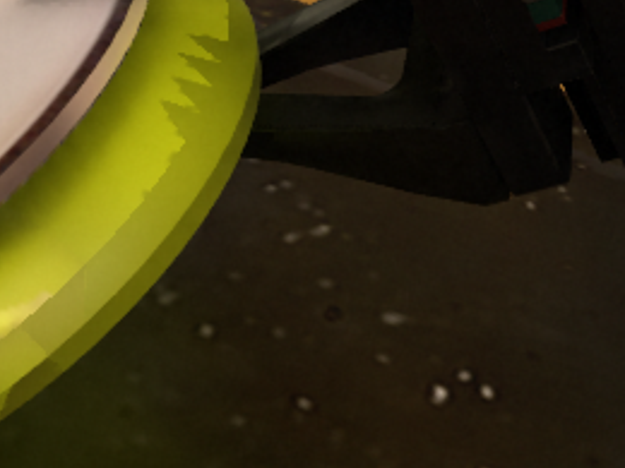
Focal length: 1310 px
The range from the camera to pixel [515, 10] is 0.190m.
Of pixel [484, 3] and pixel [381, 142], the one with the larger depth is pixel [381, 142].
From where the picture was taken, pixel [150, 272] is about 0.202m away.
